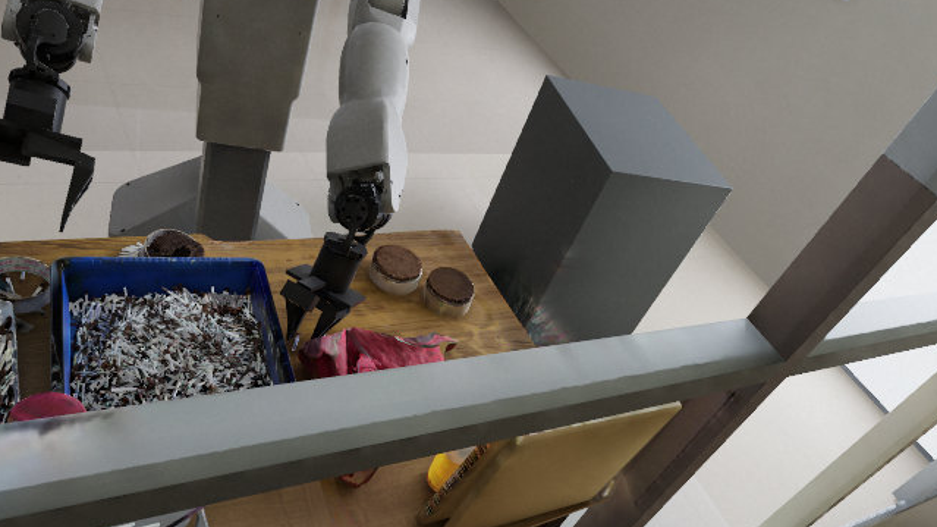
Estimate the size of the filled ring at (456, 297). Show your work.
Actual size ≈ 8.4 cm
Opposite edges: (425, 282), (471, 302)
Size in the image = sqrt((471 - 425)^2 + (302 - 282)^2) = 50 px
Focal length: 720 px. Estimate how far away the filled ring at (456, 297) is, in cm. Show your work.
Depth = focal length * actual size / size in the image = 720 * 8.4 / 50 = 121.0 cm
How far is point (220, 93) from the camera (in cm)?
130.6
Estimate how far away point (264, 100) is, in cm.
133.6
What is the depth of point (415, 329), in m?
1.138
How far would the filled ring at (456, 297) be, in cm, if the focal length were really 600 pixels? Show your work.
Depth = focal length * actual size / size in the image = 600 * 8.4 / 50 = 100.8 cm
